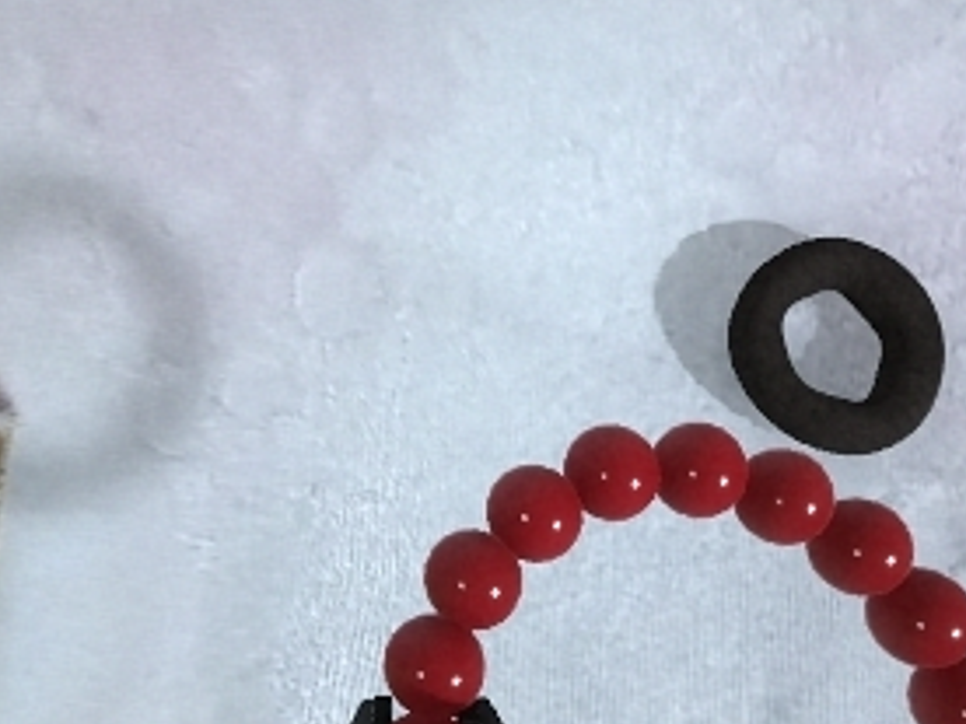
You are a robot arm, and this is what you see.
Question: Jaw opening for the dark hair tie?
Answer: 4.7 centimetres

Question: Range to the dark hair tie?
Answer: 18.0 centimetres

